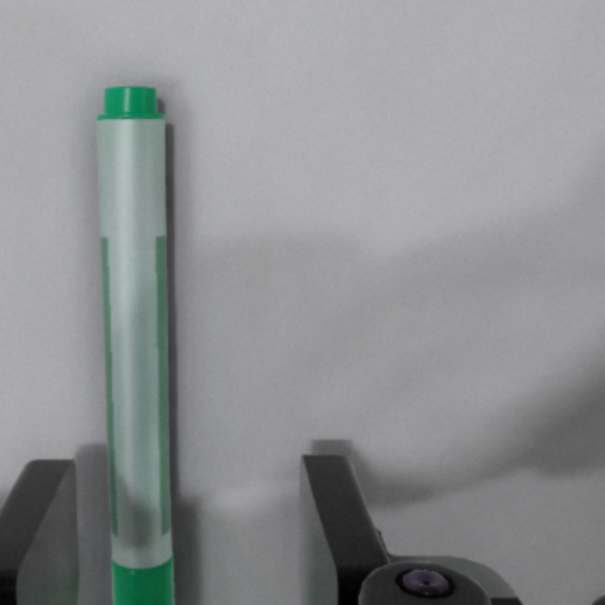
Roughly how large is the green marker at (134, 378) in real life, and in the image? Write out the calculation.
Real size ≈ 7.5 cm
Edges: (130, 86), (138, 568)
Size in the image = √((138 − 130)² + (568 − 86)²) = 482 px
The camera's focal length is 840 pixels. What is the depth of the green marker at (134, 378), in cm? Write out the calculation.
Depth = focal length × real size ÷ size in the image = 840 × 7.5 ÷ 482 = 13.1 cm
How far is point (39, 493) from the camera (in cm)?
10.7
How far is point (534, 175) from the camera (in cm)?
13.4
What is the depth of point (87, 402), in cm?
14.0
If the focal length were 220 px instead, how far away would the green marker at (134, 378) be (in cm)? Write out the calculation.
Depth = focal length × real size ÷ size in the image = 220 × 7.5 ÷ 482 = 3.4 cm
